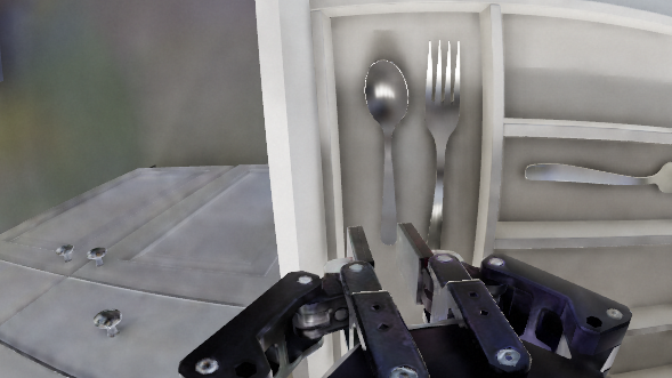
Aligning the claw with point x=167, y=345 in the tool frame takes 0.163 m to the left and 0.152 m down.
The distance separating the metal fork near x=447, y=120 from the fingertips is 0.112 m.
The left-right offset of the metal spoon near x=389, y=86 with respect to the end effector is 0.020 m to the right.
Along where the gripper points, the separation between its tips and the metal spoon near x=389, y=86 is 0.087 m.
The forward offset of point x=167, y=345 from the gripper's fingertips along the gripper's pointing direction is 0.098 m.
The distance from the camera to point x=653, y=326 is 0.210 m.
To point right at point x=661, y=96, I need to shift 0.230 m to the right and 0.089 m up.
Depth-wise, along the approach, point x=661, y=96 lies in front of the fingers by 0.040 m.
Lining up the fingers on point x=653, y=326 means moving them 0.260 m to the right and 0.094 m down.
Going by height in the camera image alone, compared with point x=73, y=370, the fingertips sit higher.
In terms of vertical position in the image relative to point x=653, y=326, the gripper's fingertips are further up.
